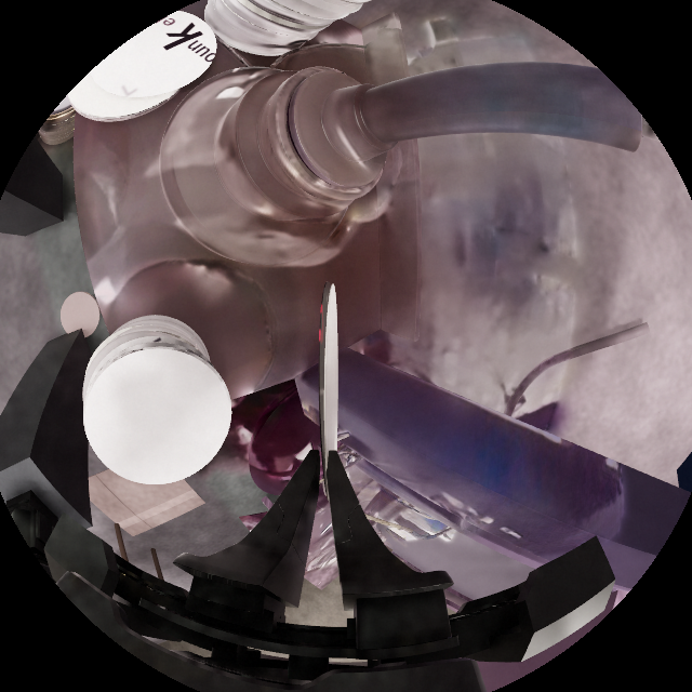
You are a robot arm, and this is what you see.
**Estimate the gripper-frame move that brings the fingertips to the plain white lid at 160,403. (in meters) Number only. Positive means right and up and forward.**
-0.138, -0.018, 0.049

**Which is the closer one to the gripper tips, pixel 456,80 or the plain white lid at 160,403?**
plain white lid at 160,403

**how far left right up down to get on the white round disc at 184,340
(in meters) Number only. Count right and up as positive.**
-0.138, 0.010

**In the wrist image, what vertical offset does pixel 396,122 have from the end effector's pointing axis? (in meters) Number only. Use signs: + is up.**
0.172

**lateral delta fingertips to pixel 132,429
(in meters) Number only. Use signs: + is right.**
-0.161

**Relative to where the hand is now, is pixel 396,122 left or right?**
right

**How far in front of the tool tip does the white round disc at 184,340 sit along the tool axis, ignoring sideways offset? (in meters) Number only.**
0.108

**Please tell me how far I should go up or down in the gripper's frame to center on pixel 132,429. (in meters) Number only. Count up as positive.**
-0.029

